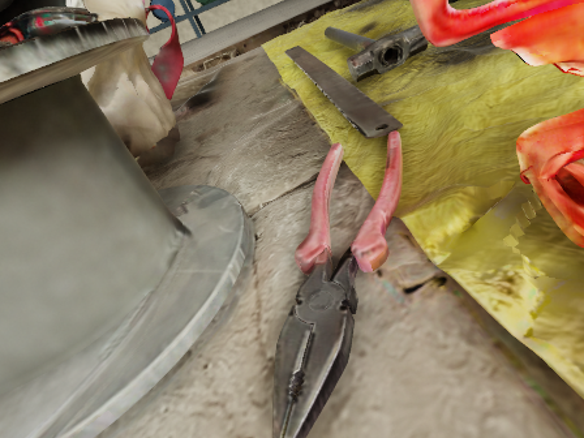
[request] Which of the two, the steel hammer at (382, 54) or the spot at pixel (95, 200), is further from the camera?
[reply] The steel hammer at (382, 54).
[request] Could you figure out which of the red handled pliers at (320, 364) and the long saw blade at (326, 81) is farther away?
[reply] The long saw blade.
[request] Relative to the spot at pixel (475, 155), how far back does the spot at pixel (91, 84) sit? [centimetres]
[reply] 16.5 centimetres.
